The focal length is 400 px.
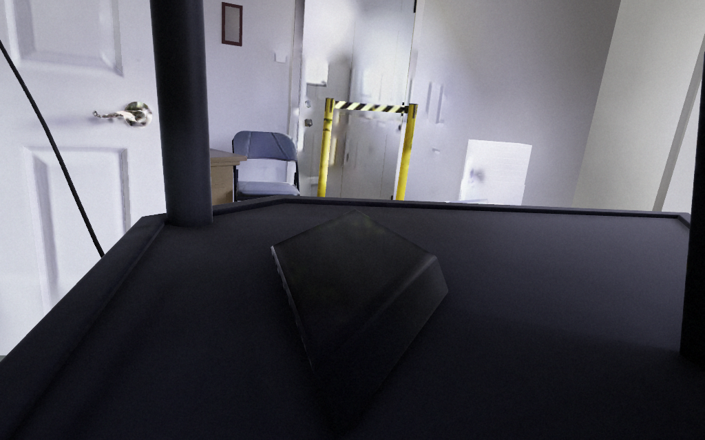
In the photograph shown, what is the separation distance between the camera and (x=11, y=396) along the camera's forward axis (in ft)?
0.34

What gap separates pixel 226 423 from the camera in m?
0.11

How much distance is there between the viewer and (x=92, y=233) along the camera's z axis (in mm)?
314

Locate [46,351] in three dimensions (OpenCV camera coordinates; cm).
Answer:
(-9.5, 4.1, 12.4)

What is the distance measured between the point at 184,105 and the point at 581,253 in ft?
0.92

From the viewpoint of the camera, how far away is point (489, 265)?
0.24 meters

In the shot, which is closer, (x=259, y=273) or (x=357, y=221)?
(x=259, y=273)

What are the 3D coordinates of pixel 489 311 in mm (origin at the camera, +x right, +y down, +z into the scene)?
(63, 42, 183)

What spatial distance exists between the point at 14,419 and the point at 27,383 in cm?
1.3

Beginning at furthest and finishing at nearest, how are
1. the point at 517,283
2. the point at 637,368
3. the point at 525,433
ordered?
1. the point at 517,283
2. the point at 637,368
3. the point at 525,433

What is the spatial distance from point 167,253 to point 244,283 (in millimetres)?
58

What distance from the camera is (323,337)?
11.3cm

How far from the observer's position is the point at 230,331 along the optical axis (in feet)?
0.49

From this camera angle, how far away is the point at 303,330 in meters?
0.12

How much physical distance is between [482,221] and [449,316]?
0.19 metres

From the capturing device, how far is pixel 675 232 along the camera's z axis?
0.37 metres

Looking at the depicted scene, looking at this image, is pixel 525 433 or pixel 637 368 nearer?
pixel 525 433
